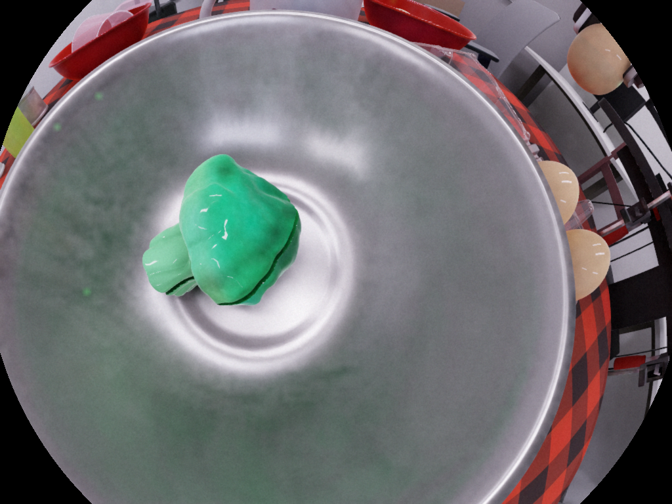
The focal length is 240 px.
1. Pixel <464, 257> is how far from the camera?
0.081 meters
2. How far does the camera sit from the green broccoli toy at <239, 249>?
0.062 meters
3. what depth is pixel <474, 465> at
0.033 meters
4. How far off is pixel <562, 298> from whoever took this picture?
0.044 meters
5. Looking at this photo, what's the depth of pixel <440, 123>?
0.083 meters
